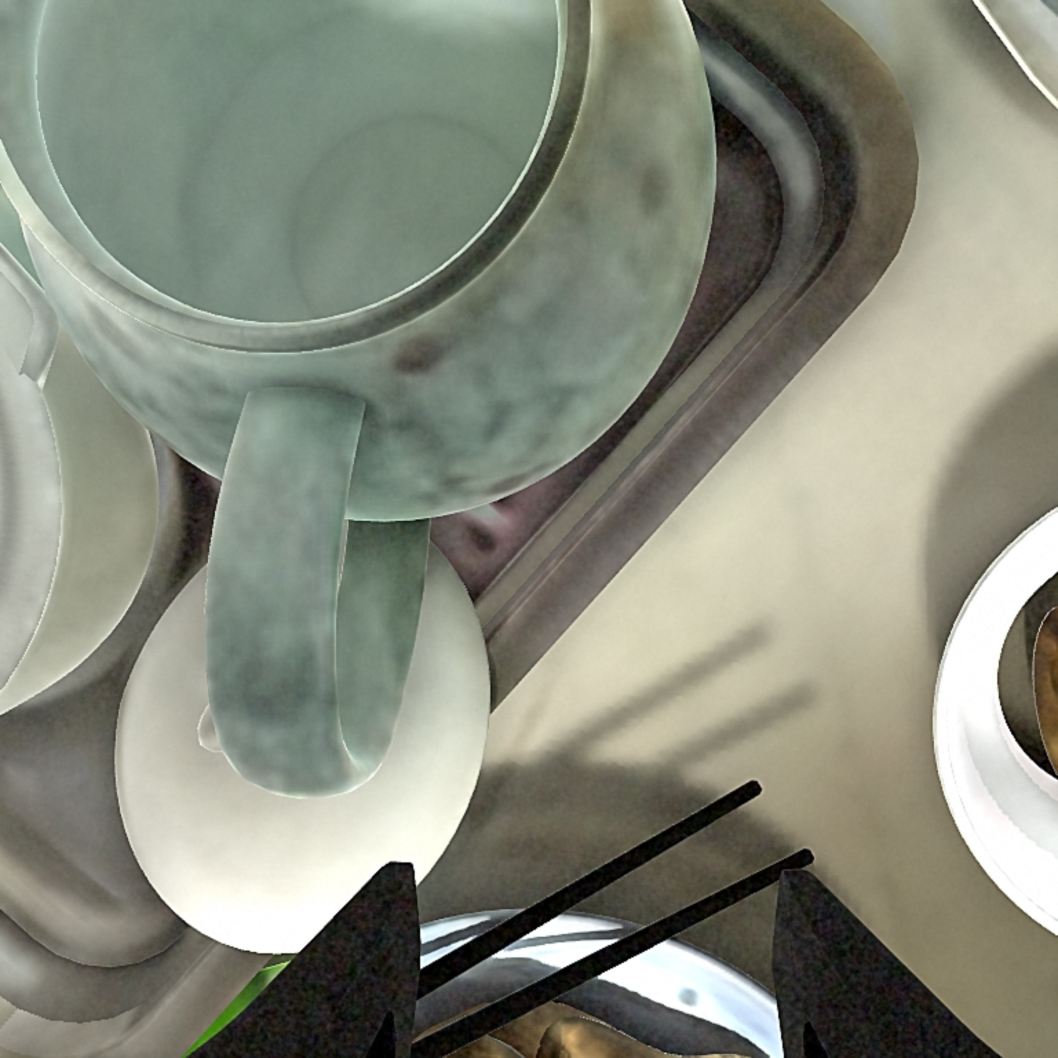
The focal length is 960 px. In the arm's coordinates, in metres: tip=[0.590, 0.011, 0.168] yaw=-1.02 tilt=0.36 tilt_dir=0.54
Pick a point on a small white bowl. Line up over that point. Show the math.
Small white bowl: at (1007, 816)
Spot straight below the gripper: (587, 661)
Error right in the image: about 0.100 m
Error up in the image: about -0.033 m
Image right, in the arm's axes = (cos(yaw), sin(yaw)) = (cos(-1.02), sin(-1.02)) = (0.523, -0.852)
Image up, in the arm's axes = (-sin(yaw), cos(yaw)) = (0.852, 0.523)
Move = error right * image right + error up * image up = 0.100 * (0.523, -0.852) + (-0.033) * (0.852, 0.523) = (0.024, -0.102) m
Goal = tip + move = (0.590, 0.011) + (0.024, -0.102) = (0.614, -0.091) m
Length of the move = sqrt(0.024^2 + (-0.102)^2) = 0.105 m
Lined up to begin with (within 0.02 m)? 0.105 >= 0.02, so no
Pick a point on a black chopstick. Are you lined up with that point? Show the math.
Black chopstick: at (558, 987)
Spot straight below the gripper: (587, 661)
Error right in the image: about -0.007 m
Error up in the image: about -0.067 m
Image right, in the arm's axes = (cos(yaw), sin(yaw)) = (cos(-1.02), sin(-1.02)) = (0.523, -0.852)
Image up, in the arm's axes = (-sin(yaw), cos(yaw)) = (0.852, 0.523)
Move = error right * image right + error up * image up = -0.007 * (0.523, -0.852) + (-0.067) * (0.852, 0.523) = (-0.061, -0.029) m
Goal = tip + move = (0.590, 0.011) + (-0.061, -0.029) = (0.529, -0.018) m
Length of the move = sqrt((-0.061)^2 + (-0.029)^2) = 0.068 m
Lined up (within 0.02 m)? 0.068 >= 0.02, so no
